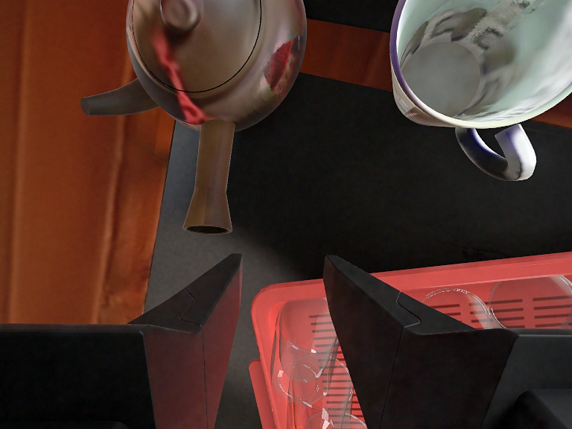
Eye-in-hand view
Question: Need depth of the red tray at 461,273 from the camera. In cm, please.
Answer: That's 17.1 centimeters.

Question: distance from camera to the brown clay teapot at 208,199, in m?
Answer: Estimated at 0.162 meters.

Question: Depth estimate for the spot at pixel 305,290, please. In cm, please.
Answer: It's about 18.8 centimeters away.

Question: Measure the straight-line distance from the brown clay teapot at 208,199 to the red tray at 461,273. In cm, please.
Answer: Best guess: 14.9 centimeters.

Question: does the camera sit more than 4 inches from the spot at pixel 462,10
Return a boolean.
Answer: True

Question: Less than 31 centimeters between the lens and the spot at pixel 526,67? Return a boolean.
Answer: True

